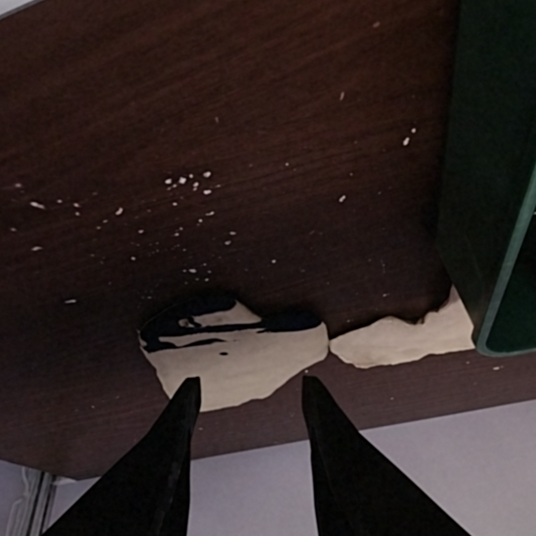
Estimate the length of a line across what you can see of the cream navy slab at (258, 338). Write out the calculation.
Real span ≈ 16.5 cm
Edge pixels: (155, 367), (322, 321)
Span in pixels = √((322 − 155)² + (367 − 321)²) = 173 px
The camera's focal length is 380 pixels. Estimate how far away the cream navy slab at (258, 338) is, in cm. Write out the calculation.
Depth = focal length × real span ÷ span in pixels = 380 × 16.5 ÷ 173 = 36.2 cm
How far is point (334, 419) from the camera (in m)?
0.106
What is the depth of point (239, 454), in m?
0.682
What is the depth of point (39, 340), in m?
0.341
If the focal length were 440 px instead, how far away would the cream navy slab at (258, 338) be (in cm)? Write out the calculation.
Depth = focal length × real span ÷ span in pixels = 440 × 16.5 ÷ 173 = 42.0 cm
